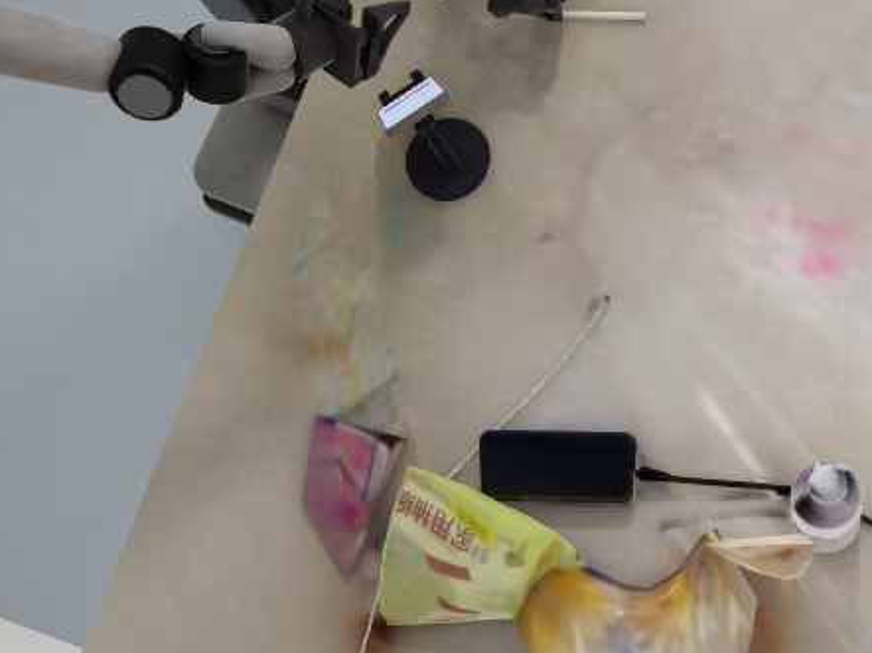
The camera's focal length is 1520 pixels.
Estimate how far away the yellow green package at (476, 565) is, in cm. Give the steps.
Real size ~ 13.2 cm
Edge pixels: (457, 621), (499, 503)
Size in pixels = sqrt((499 - 457)**2 + (621 - 503)**2) = 125 px
Distance from the camera = focal length * real size / size in pixels = 1520 * 13.2 / 125 = 160.5 cm
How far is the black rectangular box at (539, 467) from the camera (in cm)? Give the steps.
Real size ~ 16.6 cm
Edge pixels: (479, 466), (635, 470)
Size in pixels = sqrt((635 - 479)**2 + (470 - 466)**2) = 156 px
Distance from the camera = focal length * real size / size in pixels = 1520 * 16.6 / 156 = 161.7 cm
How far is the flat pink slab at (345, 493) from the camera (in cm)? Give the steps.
Real size ~ 9.2 cm
Edge pixels: (306, 477), (380, 508)
Size in pixels = sqrt((380 - 306)**2 + (508 - 477)**2) = 80 px
Distance from the camera = focal length * real size / size in pixels = 1520 * 9.2 / 80 = 174.8 cm
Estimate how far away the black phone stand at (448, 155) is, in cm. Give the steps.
Real size ~ 9.8 cm
Edge pixels: (439, 201), (456, 118)
Size in pixels = sqrt((456 - 439)**2 + (201 - 118)**2) = 85 px
Distance from the camera = focal length * real size / size in pixels = 1520 * 9.8 / 85 = 175.2 cm
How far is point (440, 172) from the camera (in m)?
1.70
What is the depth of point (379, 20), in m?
1.39
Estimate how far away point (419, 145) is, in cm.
170.6
